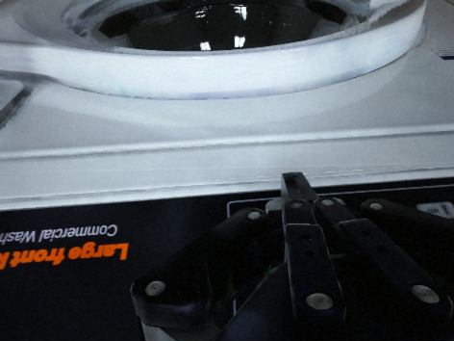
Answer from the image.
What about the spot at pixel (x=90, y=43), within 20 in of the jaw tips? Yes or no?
Yes

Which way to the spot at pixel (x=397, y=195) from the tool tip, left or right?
Right, I think.

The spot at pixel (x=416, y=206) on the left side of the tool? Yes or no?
No

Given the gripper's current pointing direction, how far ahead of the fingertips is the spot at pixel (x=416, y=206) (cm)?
0.9 cm in the pointing direction.

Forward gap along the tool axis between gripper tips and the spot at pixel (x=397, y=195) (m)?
Looks like 0.017 m.

